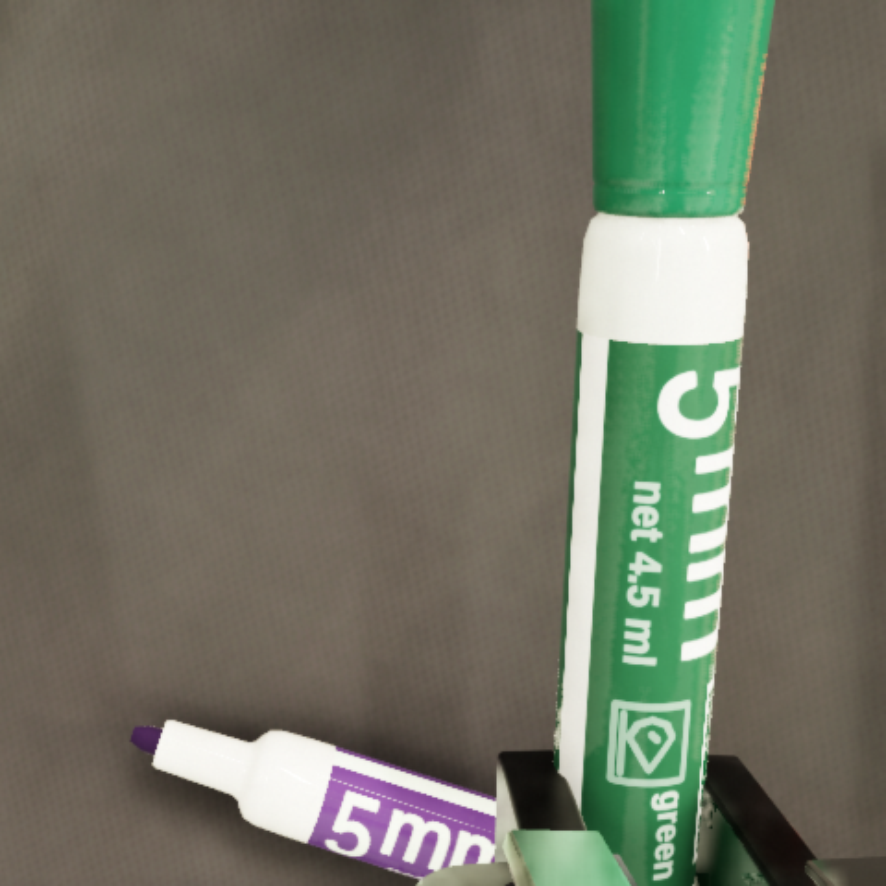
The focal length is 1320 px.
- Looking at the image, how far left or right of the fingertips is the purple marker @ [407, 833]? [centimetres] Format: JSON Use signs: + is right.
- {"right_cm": -2.3}
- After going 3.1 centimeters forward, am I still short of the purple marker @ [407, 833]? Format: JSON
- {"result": true}
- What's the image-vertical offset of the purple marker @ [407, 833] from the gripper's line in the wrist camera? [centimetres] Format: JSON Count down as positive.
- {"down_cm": 2.7}
